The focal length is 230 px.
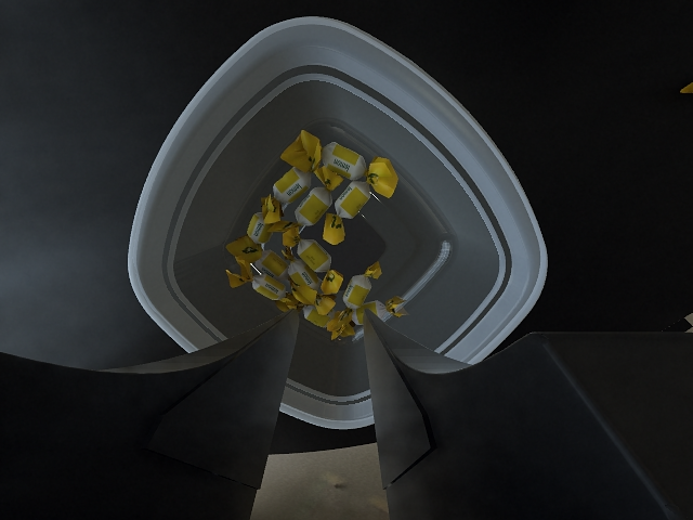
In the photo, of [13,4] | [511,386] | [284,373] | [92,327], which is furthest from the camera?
[92,327]

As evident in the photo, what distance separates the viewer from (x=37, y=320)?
0.203m

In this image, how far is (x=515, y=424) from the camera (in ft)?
0.063

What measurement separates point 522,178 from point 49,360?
0.424m

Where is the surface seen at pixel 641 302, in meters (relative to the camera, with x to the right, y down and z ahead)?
(0.213, 0.031, 0.167)

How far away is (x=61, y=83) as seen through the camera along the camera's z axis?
0.140 m

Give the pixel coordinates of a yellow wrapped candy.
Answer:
[363, 288]

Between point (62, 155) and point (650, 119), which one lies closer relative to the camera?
point (650, 119)

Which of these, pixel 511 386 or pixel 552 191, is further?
pixel 552 191

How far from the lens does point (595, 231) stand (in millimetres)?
152

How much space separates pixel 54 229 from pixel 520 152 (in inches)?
12.87

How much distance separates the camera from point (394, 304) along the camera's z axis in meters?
0.164

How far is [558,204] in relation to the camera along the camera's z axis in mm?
148

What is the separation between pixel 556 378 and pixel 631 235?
222 mm

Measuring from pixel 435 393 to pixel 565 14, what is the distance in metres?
0.193

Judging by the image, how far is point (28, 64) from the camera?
0.451ft

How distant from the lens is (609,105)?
12.9 centimetres

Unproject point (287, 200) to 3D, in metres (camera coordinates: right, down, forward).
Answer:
(-0.036, -0.036, 0.143)
